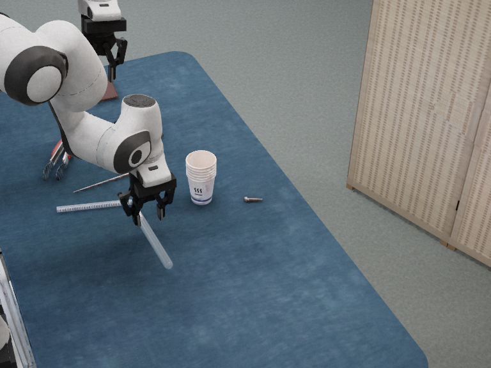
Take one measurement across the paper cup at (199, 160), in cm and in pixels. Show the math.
Actual size: about 7.3 cm
Endpoints: (186, 160), (215, 160)
Size in the image = 215 - 186 = 29 px
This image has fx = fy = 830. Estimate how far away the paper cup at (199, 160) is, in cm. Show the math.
Depth = focal length * actual size / size in the image = 830 * 7.3 / 29 = 208.9 cm
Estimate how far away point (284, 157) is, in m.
3.504
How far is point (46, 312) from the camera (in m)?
1.803
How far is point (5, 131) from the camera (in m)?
2.327
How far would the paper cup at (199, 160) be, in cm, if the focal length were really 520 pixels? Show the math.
Depth = focal length * actual size / size in the image = 520 * 7.3 / 29 = 130.9 cm
